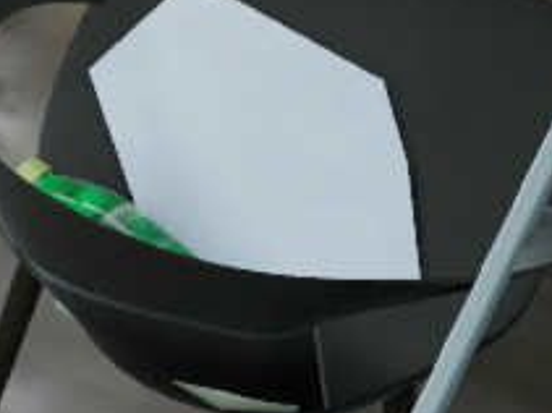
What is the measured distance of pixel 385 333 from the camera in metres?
4.409

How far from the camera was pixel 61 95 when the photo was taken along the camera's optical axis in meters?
4.537

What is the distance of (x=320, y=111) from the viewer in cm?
452.5

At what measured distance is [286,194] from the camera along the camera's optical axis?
4.478m

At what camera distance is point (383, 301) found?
162.95 inches

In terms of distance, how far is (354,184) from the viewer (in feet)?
14.711

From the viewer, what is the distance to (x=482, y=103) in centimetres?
453.9

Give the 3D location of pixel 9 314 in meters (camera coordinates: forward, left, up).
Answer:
(4.528, 0.216, -0.088)

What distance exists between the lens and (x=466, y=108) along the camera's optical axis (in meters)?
4.536

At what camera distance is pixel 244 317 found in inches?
163.33
